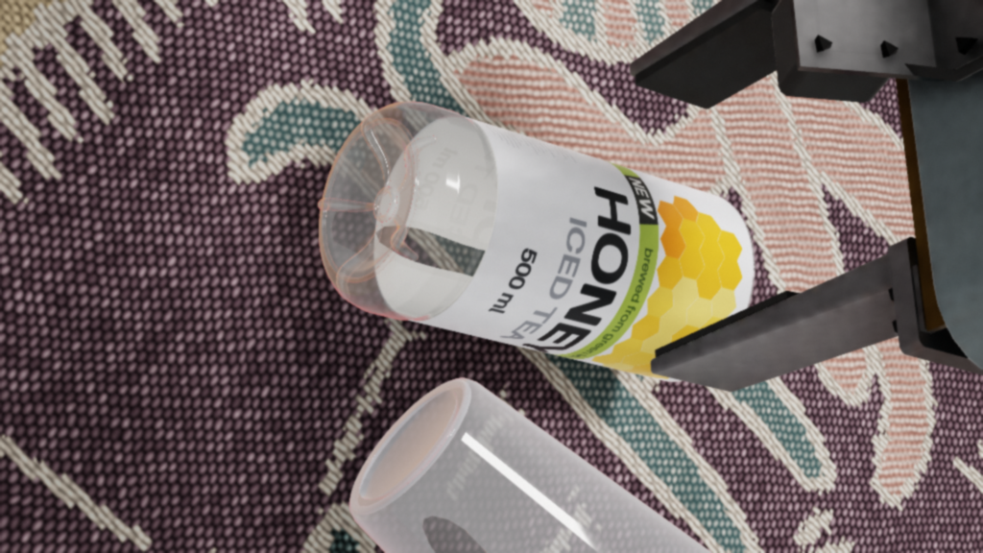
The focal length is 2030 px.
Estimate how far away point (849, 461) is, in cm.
67.9
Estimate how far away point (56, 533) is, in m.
0.499
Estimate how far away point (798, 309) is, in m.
0.501
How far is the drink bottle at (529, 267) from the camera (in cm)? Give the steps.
True size ≈ 5.6 cm
Edges: (505, 343), (567, 149)
Apparent size = √((567 − 505)² + (343 − 149)²) = 204 px
Distance from the camera = focal length × true size / apparent size = 2030 × 5.6 / 204 = 55.7 cm
